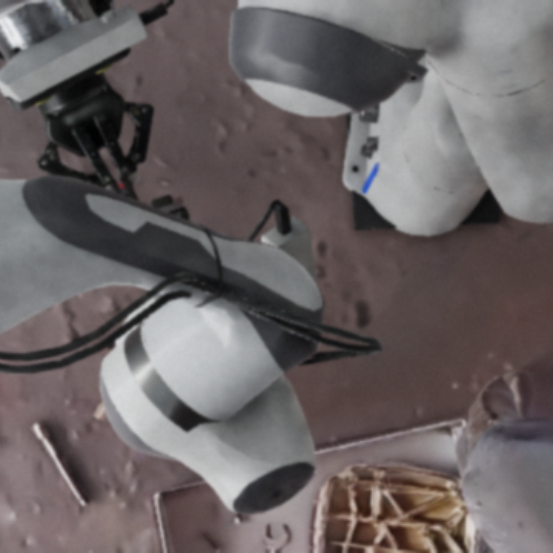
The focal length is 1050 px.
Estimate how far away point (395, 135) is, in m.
1.118
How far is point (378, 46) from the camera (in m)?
0.588
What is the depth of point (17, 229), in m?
0.603
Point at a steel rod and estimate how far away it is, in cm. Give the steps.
Pixel: (69, 480)
Opposite edges: (34, 424), (87, 502)
Span in the image = sqrt((87 - 34)^2 + (502 - 424)^2) = 94 px
Real span ≈ 10.3 cm
Distance = focal length * real span / span in the image = 1050 * 10.3 / 94 = 115.1 cm
